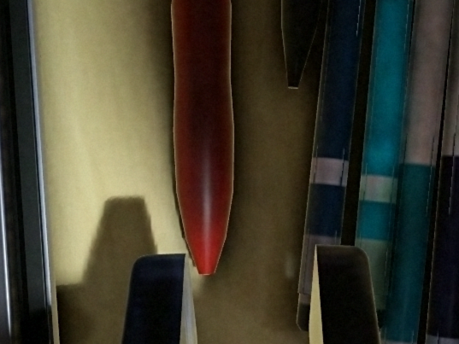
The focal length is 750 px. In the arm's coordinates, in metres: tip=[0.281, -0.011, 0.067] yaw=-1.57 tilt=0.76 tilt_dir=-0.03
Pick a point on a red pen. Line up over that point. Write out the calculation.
Red pen: pixel (214, 122)
Where the gripper would land: (248, 273)
Error right in the picture: about -0.006 m
Error up in the picture: about 0.029 m
Picture right, in the arm's axes = (cos(yaw), sin(yaw)) = (cos(-1.57), sin(-1.57)) = (0.001, -1.000)
Picture up, in the arm's axes = (-sin(yaw), cos(yaw)) = (1.000, 0.001)
Move = error right * picture right + error up * picture up = -0.006 * (0.001, -1.000) + 0.029 * (1.000, 0.001) = (0.029, 0.006) m
Target = tip + move = (0.281, -0.011) + (0.029, 0.006) = (0.310, -0.005) m
Length of the move = sqrt(0.029^2 + 0.006^2) = 0.030 m
Lined up before moving (within 0.02 m)? 0.030 >= 0.02, so no
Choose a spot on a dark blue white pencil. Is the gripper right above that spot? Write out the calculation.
Dark blue white pencil: pixel (322, 183)
Where the gripper would land: (248, 273)
Error right in the picture: about 0.014 m
Error up in the picture: about 0.018 m
Picture right, in the arm's axes = (cos(yaw), sin(yaw)) = (cos(-1.57), sin(-1.57)) = (0.001, -1.000)
Picture up, in the arm's axes = (-sin(yaw), cos(yaw)) = (1.000, 0.001)
Move = error right * picture right + error up * picture up = 0.014 * (0.001, -1.000) + 0.018 * (1.000, 0.001) = (0.018, -0.014) m
Target = tip + move = (0.281, -0.011) + (0.018, -0.014) = (0.299, -0.025) m
Length of the move = sqrt(0.018^2 + (-0.014)^2) = 0.023 m
Lined up (within 0.02 m)? 0.023 >= 0.02, so no
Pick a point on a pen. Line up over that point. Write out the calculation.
Pen: pixel (300, 31)
Where the gripper would land: (248, 273)
Error right in the picture: about 0.010 m
Error up in the picture: about 0.047 m
Picture right, in the arm's axes = (cos(yaw), sin(yaw)) = (cos(-1.57), sin(-1.57)) = (0.001, -1.000)
Picture up, in the arm's axes = (-sin(yaw), cos(yaw)) = (1.000, 0.001)
Move = error right * picture right + error up * picture up = 0.010 * (0.001, -1.000) + 0.047 * (1.000, 0.001) = (0.047, -0.010) m
Target = tip + move = (0.281, -0.011) + (0.047, -0.010) = (0.328, -0.021) m
Length of the move = sqrt(0.047^2 + (-0.010)^2) = 0.048 m
Lined up before moving (within 0.02 m)? 0.048 >= 0.02, so no
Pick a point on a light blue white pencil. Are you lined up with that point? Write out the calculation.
Light blue white pencil: pixel (385, 199)
Where the gripper would land: (248, 273)
Error right in the picture: about 0.026 m
Error up in the picture: about 0.015 m
Picture right, in the arm's axes = (cos(yaw), sin(yaw)) = (cos(-1.57), sin(-1.57)) = (0.001, -1.000)
Picture up, in the arm's axes = (-sin(yaw), cos(yaw)) = (1.000, 0.001)
Move = error right * picture right + error up * picture up = 0.026 * (0.001, -1.000) + 0.015 * (1.000, 0.001) = (0.015, -0.026) m
Target = tip + move = (0.281, -0.011) + (0.015, -0.026) = (0.296, -0.037) m
Length of the move = sqrt(0.015^2 + (-0.026)^2) = 0.030 m
Lined up (within 0.02 m)? 0.030 >= 0.02, so no
